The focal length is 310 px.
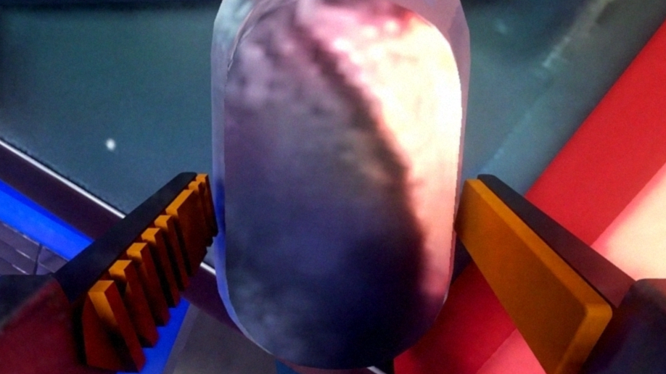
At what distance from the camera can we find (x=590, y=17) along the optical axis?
12.8 centimetres

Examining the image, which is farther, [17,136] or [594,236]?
[17,136]

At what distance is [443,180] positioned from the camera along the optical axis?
0.205 feet

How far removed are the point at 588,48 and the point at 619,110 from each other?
32mm

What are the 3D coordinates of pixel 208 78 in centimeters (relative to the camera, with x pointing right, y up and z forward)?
(-6.4, 5.5, 15.6)

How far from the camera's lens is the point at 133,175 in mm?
169

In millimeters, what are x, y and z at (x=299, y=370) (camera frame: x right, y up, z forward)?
(-19, -106, 174)

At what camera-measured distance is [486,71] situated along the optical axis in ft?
0.446

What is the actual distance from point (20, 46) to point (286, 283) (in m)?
0.221

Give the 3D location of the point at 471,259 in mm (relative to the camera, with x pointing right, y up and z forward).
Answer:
(66, -35, 147)

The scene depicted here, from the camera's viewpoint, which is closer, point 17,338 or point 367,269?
point 17,338

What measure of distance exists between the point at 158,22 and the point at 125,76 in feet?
0.111

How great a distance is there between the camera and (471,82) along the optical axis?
0.137m

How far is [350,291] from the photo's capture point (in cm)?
6.3

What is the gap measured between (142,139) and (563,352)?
190mm

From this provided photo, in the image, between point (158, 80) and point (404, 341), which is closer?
point (404, 341)

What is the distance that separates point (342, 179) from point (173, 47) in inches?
5.76

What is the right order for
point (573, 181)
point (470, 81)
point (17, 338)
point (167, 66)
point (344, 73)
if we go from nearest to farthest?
1. point (17, 338)
2. point (344, 73)
3. point (573, 181)
4. point (470, 81)
5. point (167, 66)

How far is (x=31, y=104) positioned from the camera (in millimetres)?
174

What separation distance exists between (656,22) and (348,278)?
0.164 metres

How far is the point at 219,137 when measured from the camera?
0.245 ft

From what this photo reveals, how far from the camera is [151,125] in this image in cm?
16.4

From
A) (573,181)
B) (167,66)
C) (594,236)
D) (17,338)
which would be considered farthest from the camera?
(167,66)
